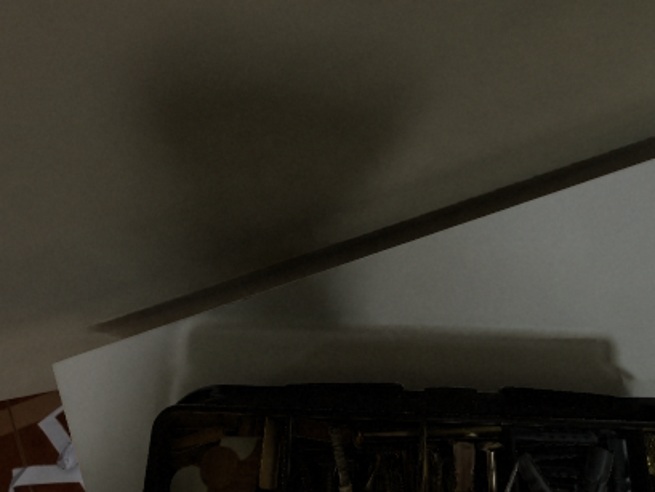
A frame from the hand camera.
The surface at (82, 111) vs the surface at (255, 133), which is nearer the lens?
The surface at (82, 111)
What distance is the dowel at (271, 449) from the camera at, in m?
0.201 m
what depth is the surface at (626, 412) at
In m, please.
0.299 m
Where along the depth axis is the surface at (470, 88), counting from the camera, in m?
0.209 m
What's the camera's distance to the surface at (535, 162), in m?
0.412 m
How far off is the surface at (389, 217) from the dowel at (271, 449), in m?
0.262 m
